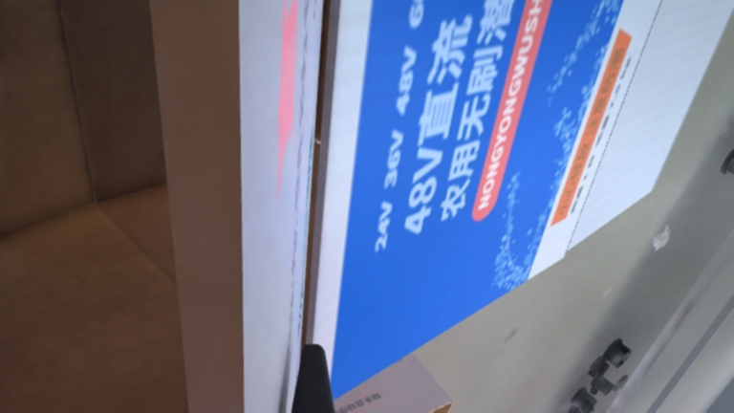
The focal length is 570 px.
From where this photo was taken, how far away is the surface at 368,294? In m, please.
0.198 meters
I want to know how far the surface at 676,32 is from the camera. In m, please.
0.267 meters
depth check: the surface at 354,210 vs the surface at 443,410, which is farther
the surface at 443,410
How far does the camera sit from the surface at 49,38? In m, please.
0.298 meters
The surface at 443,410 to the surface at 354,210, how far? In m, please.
0.700 meters
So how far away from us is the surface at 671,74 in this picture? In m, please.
0.292 meters
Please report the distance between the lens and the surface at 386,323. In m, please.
0.217 meters
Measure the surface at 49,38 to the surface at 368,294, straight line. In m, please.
0.227 meters
